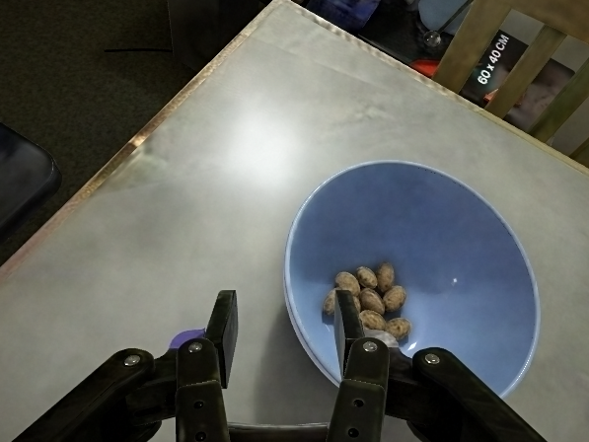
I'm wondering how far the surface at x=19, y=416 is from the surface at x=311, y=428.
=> approximately 8.3 in
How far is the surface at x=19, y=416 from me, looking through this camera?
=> approximately 8.9 in
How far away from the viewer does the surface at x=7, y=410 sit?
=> approximately 8.9 in
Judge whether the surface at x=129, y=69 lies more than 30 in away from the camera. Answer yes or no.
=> yes
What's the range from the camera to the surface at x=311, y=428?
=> approximately 4.0 in
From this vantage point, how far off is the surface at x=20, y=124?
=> approximately 44.5 in
